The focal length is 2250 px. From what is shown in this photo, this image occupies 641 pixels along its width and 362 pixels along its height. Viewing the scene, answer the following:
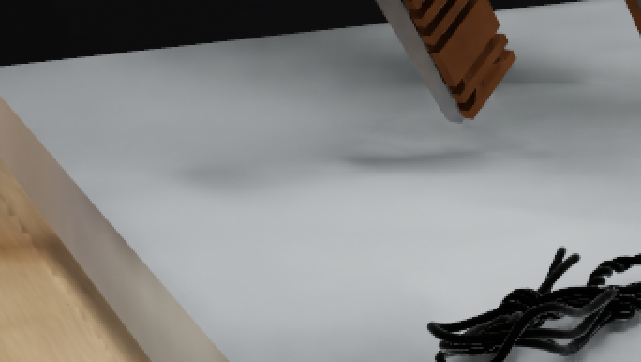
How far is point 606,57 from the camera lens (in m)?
0.65

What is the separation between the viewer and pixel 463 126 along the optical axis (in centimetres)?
57.0

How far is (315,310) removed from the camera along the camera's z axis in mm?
423

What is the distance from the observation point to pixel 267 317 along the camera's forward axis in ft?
1.38

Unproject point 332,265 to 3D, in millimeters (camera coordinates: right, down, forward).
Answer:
(2, 17, 452)

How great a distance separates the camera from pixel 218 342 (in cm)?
40.8

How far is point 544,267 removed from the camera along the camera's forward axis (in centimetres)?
43.9

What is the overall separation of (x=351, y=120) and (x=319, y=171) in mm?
56

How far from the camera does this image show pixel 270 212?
49.8 centimetres

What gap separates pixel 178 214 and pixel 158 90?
148mm

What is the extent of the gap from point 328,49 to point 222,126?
107 mm

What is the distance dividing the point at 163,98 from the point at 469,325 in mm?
264

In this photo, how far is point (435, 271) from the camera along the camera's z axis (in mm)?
442

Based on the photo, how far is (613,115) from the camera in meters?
0.57

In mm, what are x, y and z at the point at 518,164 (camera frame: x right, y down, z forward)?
(46, -4, 526)

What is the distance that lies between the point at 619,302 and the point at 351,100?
226 millimetres

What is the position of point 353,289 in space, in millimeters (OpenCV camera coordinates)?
(6, 21, 434)
